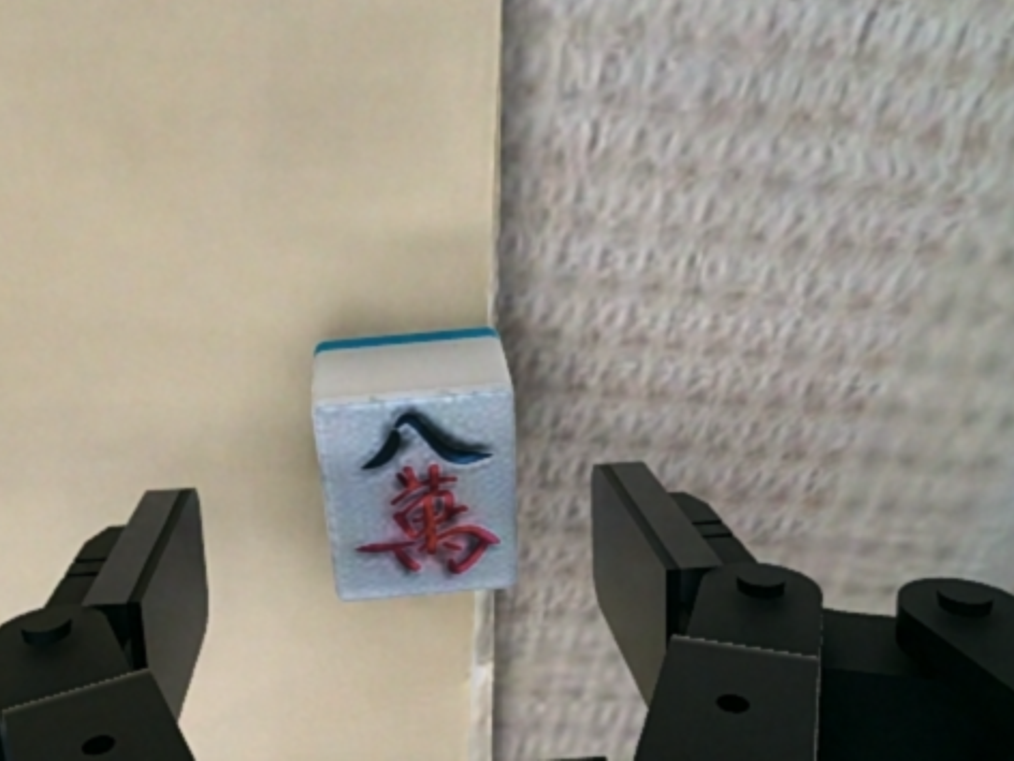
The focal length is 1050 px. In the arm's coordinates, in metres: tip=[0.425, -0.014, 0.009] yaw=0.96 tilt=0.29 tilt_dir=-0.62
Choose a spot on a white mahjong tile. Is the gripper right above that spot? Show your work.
White mahjong tile: pixel (435, 519)
Spot straight below the gripper: (393, 461)
Offset right in the picture ≈ 0.006 m
Offset up in the picture ≈ -0.013 m
Picture right, in the arm's axes = (cos(yaw), sin(yaw)) = (cos(0.96), sin(0.96)) = (0.574, 0.819)
Picture up, in the arm's axes = (-sin(yaw), cos(yaw)) = (-0.819, 0.574)
Move = offset right · picture right + offset up · picture up = 0.006 · (0.574, 0.819) + (-0.013) · (-0.819, 0.574) = (0.014, -0.003) m
Target = tip + move = (0.425, -0.014) + (0.014, -0.003) = (0.439, -0.017) m
Length of the move = √(0.014² + (-0.003)²) = 0.014 m
Lined up (within 0.02 m)? 0.014 < 0.02, so yes
